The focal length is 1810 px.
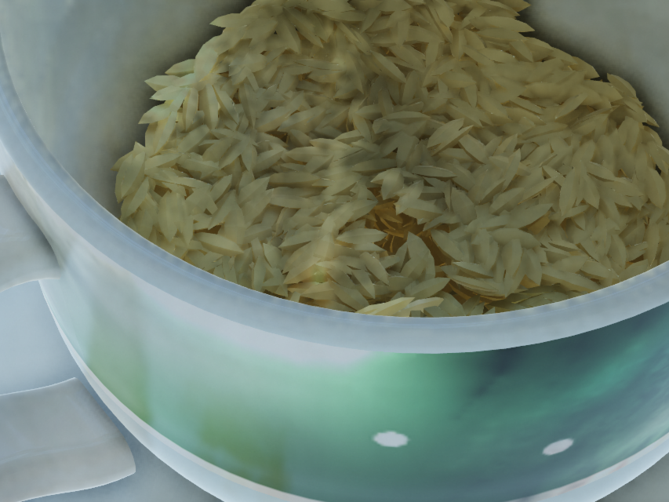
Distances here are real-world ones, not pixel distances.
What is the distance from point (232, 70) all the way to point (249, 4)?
0.069 feet

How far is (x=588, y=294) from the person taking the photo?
0.681 ft

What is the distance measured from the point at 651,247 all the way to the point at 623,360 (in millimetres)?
72

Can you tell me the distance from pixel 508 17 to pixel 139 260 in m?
0.12

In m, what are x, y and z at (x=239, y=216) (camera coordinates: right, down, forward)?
(-0.015, -0.005, 0.286)

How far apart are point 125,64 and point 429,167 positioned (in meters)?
0.05

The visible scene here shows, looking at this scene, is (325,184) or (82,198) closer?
(82,198)

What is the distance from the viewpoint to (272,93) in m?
0.30

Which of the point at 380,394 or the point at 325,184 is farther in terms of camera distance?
the point at 325,184

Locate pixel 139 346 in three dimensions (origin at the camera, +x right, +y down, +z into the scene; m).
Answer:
(-0.024, 0.012, 0.227)

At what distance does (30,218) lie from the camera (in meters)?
0.23

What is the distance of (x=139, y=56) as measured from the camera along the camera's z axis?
0.990 ft

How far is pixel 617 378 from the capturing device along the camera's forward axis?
0.22m

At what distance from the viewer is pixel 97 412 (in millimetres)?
271

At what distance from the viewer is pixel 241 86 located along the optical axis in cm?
29.7

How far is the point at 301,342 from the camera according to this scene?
20.7cm

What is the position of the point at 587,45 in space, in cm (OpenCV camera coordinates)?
(4.4, -3.5, 31.2)

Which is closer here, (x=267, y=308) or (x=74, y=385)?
(x=267, y=308)

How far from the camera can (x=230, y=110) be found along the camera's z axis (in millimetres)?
294

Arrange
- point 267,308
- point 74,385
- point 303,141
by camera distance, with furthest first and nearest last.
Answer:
point 303,141
point 74,385
point 267,308

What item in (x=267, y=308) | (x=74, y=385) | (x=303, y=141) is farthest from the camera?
(x=303, y=141)
